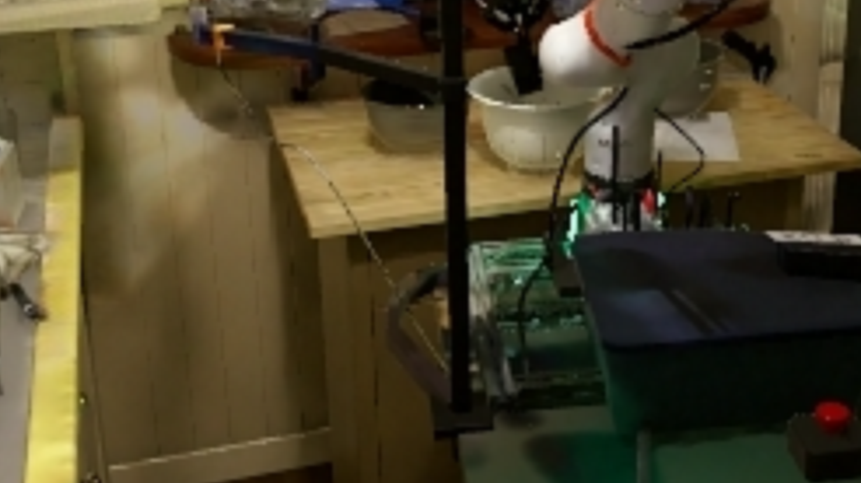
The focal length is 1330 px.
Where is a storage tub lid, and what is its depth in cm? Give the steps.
Position in the image: (656, 281)
Opposite edges: (585, 294), (853, 282)
Apparent size = √((853 - 585)² + (294 - 282)²) = 268 px
True size ≈ 37.3 cm
Distance from the camera = focal length · true size / apparent size = 1330 · 37.3 / 268 = 185.1 cm
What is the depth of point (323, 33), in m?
2.739
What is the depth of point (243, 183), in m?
2.892
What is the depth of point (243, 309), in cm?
298.3
